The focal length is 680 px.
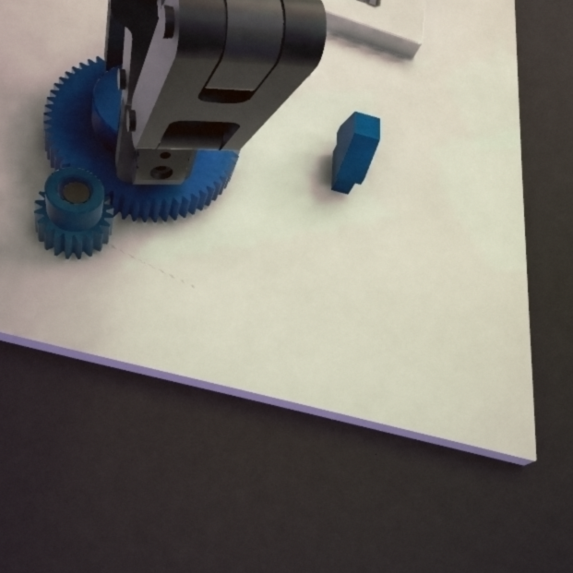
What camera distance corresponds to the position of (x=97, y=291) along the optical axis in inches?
7.81

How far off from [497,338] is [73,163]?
14.8cm

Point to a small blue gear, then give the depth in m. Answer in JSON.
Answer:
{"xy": [78, 228], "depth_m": 0.192}

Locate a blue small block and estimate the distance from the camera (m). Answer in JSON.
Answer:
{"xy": [360, 134], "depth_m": 0.222}

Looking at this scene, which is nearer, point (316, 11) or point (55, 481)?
point (316, 11)

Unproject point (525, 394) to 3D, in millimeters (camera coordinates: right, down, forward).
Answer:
(78, 35, 224)

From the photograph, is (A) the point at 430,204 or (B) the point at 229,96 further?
(A) the point at 430,204

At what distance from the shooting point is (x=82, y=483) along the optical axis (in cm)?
18.0

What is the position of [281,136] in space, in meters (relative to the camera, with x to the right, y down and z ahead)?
(-0.002, -0.054, 0.246)

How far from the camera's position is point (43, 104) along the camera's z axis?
0.223 metres

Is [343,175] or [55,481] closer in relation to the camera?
[55,481]

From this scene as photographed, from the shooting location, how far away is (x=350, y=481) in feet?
0.658

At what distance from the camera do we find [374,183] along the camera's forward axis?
248 mm

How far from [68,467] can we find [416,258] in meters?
0.131

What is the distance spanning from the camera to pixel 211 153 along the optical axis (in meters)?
0.221

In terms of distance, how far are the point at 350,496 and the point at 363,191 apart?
10.6 cm

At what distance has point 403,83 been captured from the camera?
278mm

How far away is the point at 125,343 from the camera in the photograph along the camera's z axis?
0.194 meters

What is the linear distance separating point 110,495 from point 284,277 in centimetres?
8.3
